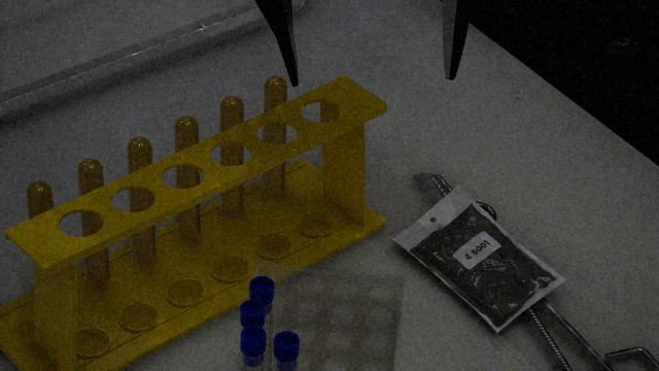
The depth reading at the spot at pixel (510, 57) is 108.5 cm.
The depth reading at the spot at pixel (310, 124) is 86.1 cm.
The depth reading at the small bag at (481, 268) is 88.4 cm.
